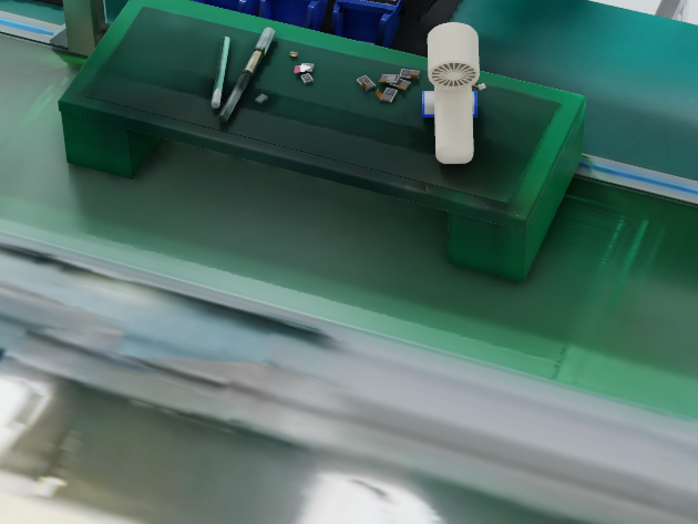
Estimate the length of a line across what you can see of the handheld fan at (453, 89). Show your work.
True size ≈ 16.9 cm
Edges: (453, 22), (453, 163)
Size in pixels = 163 − 22 = 141 px
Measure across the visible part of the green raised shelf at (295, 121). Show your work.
True size ≈ 62.4 cm
Edges: (83, 65), (564, 192)
Size in pixels = √((564 − 83)² + (192 − 65)²) = 497 px
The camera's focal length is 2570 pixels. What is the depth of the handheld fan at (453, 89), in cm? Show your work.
Depth = focal length × true size ÷ size in pixels = 2570 × 16.9 ÷ 141 = 308.0 cm
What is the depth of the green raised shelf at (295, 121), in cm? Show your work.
Depth = focal length × true size ÷ size in pixels = 2570 × 62.4 ÷ 497 = 322.7 cm
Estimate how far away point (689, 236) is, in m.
3.12
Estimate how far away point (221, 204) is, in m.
3.17
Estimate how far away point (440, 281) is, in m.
3.07
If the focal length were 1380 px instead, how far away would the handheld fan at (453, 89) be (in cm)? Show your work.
Depth = focal length × true size ÷ size in pixels = 1380 × 16.9 ÷ 141 = 165.4 cm
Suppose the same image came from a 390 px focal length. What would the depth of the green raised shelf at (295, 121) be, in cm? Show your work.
Depth = focal length × true size ÷ size in pixels = 390 × 62.4 ÷ 497 = 49.0 cm
